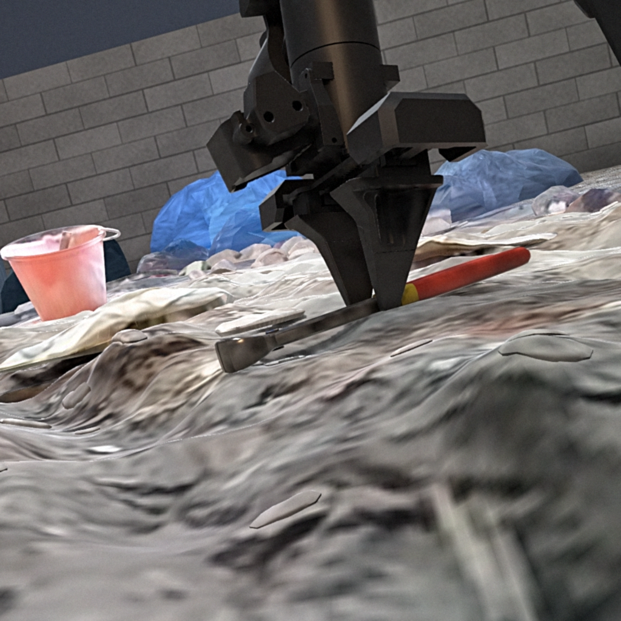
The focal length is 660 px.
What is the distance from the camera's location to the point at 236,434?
254 millimetres

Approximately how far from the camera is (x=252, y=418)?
286 mm

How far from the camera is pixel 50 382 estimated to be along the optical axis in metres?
0.613

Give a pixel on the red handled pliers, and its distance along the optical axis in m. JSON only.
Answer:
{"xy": [241, 349], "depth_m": 0.345}

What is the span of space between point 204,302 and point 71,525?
458 millimetres

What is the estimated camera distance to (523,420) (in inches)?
6.63

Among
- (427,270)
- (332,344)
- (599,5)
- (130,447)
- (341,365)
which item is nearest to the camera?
(599,5)

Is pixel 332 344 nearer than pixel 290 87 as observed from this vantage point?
No

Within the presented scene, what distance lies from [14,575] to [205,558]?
0.046 m

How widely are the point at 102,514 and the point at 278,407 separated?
0.295ft

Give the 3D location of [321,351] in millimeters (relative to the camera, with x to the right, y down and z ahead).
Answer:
(6, 22, 358)

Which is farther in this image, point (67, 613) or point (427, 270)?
point (427, 270)

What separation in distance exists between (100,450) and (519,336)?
0.217 metres

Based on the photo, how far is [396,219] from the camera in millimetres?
376

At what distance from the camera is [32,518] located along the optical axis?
19.8 cm

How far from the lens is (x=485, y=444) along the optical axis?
173 millimetres

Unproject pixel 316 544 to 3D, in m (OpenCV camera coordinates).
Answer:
(0.001, 0.058, 0.163)

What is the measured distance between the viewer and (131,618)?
0.462 ft
